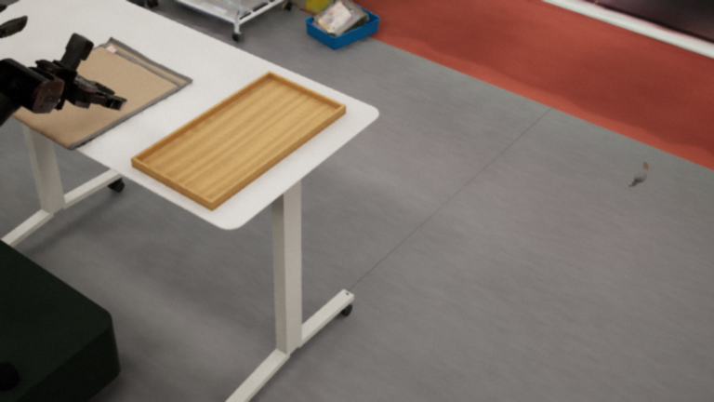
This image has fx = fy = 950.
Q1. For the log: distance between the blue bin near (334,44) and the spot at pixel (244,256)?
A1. 1.40 m

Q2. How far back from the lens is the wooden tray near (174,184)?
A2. 2.18 m

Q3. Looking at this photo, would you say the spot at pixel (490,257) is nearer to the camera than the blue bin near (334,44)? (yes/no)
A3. yes

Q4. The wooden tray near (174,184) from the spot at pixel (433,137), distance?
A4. 1.75 m

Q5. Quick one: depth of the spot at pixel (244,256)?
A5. 3.18 m

